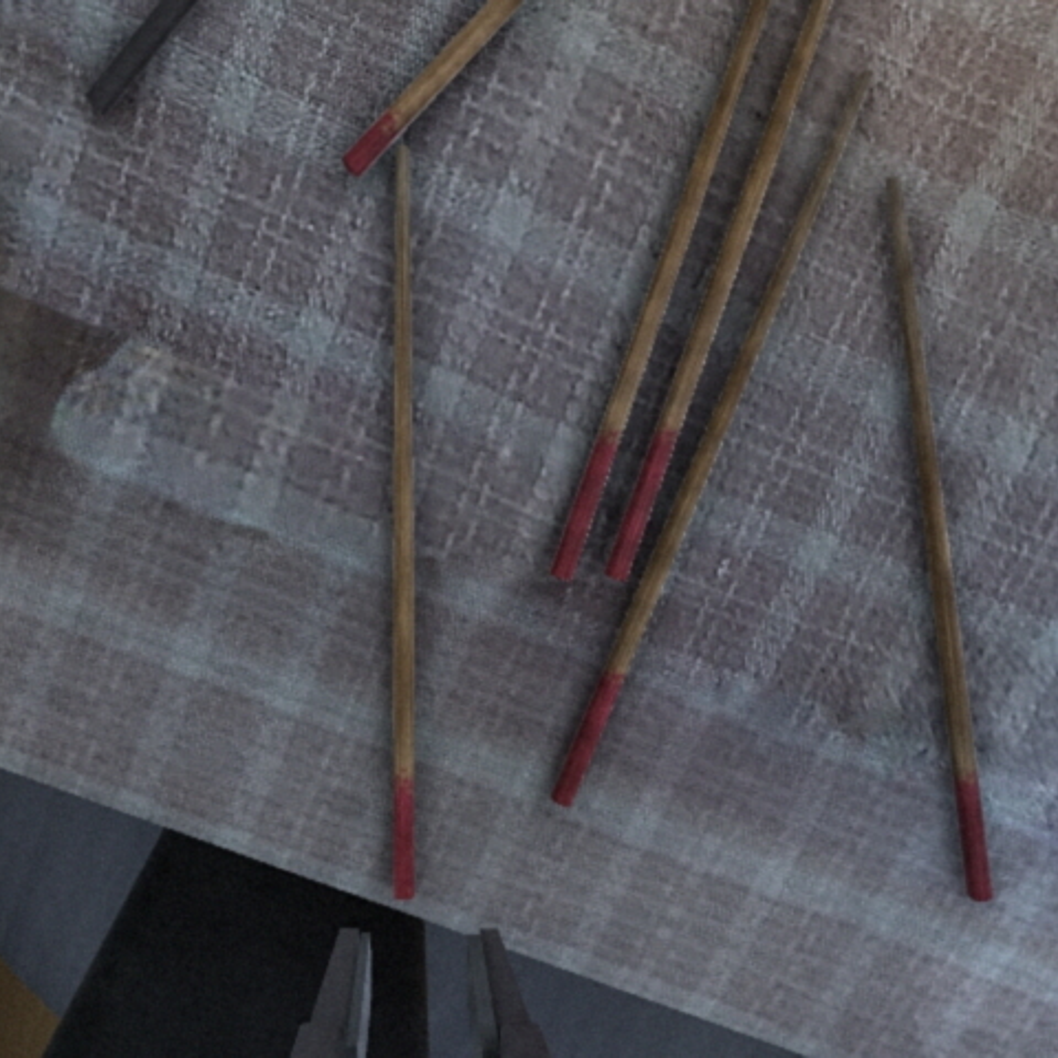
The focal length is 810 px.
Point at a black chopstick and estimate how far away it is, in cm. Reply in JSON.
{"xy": [137, 60], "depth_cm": 21.0}
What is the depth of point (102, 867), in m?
1.080
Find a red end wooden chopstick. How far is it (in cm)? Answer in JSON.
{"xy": [402, 492], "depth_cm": 23.3}
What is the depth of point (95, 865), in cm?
108.0
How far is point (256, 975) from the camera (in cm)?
36.4
